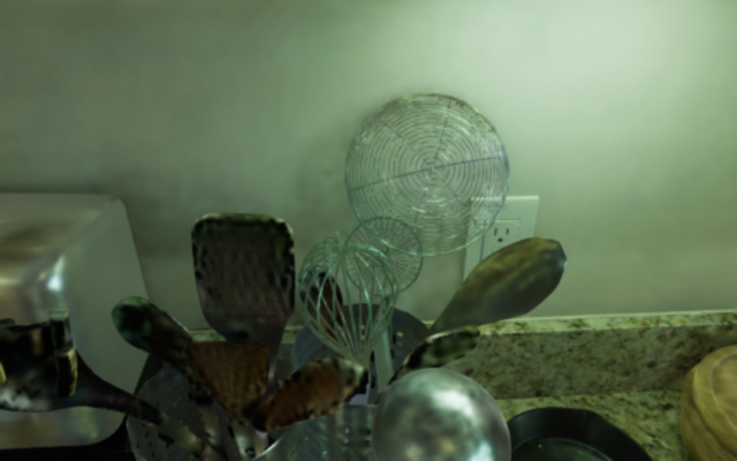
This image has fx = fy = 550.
Of the round wire skimmer near column 501, row 203 and the whisk near column 340, row 247, the more distant from the viewpoint is the round wire skimmer.
The Euclidean distance from the dark utensil near column 36, row 379 to the wooden spatula near column 245, row 391 measures 5.1 inches.
Between the wooden spatula near column 245, row 391 and the dark utensil near column 36, row 379, the object deeper in the scene is the wooden spatula.
Weighing point column 169, row 375 against point column 442, row 378 for camera distance, the nearer is point column 442, row 378.
From the look of it, point column 257, row 300 is 15.8 inches from the camera.
Point column 516, row 432 lies at roughly 22.5 inches from the camera.
In camera coordinates, point column 181, row 388 has a depth of 17.6 inches.
